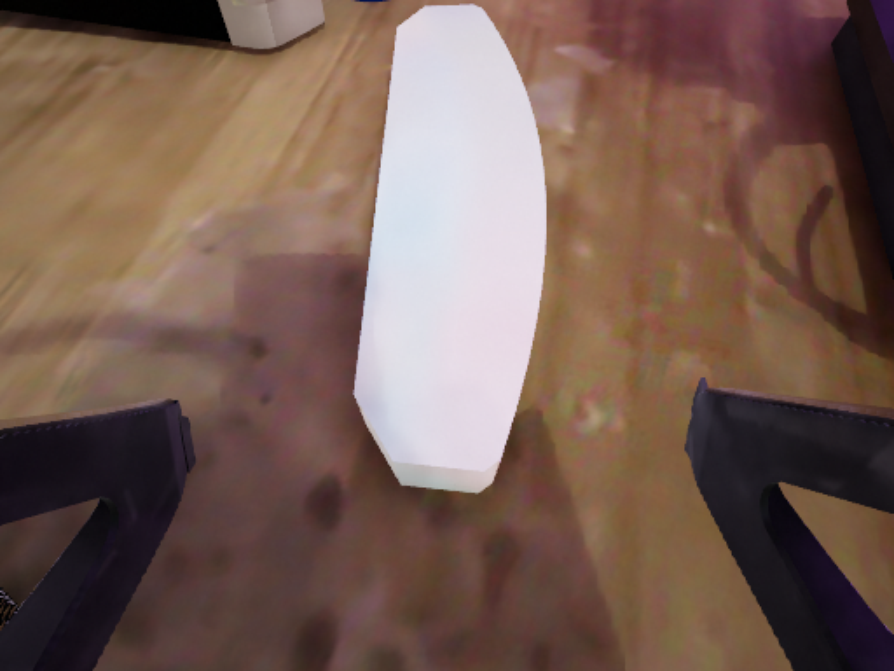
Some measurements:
The side offset from the fingertips to the spot at x=46, y=278 works out to 0.14 m left.
In the tool frame, the spot at x=203, y=430 is offset from the fingertips by 0.07 m left, 0.03 m down and 0.06 m forward.
From the current fingertip position, the spot at x=716, y=28 is reached by moving 0.14 m right, 0.11 m up and 0.22 m forward.
